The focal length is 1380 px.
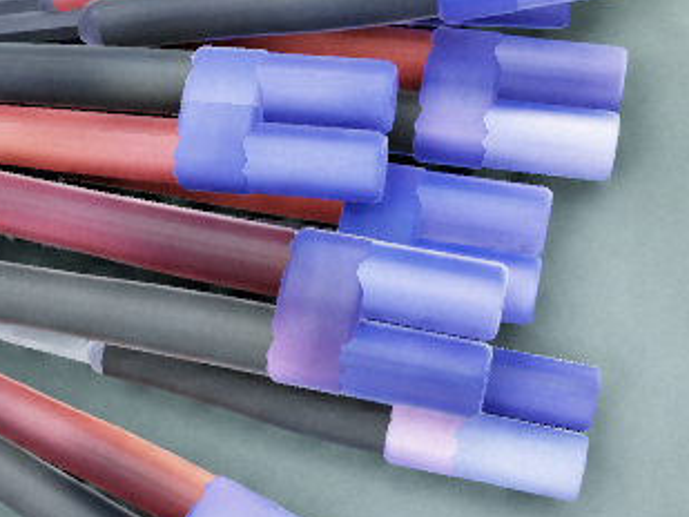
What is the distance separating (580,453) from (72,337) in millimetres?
62

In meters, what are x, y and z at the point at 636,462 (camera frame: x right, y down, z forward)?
(0.034, 0.024, 0.164)

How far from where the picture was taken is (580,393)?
0.16 metres

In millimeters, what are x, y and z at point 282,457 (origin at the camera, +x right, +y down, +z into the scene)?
(-8, 24, 166)

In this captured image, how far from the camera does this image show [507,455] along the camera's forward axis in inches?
6.14

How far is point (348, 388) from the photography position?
0.15m

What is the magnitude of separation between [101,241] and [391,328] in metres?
0.04

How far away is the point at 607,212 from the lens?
0.572 feet

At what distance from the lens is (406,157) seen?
178mm

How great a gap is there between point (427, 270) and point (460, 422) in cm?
1.8

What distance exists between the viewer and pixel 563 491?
0.16m

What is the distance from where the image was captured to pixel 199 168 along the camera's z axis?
162mm

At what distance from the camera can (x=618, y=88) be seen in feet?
0.56

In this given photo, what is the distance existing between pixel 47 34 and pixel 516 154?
0.06 metres

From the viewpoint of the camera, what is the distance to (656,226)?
0.569 feet

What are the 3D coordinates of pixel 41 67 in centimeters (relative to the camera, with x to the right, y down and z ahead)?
(-3.7, -2.3, 16.8)
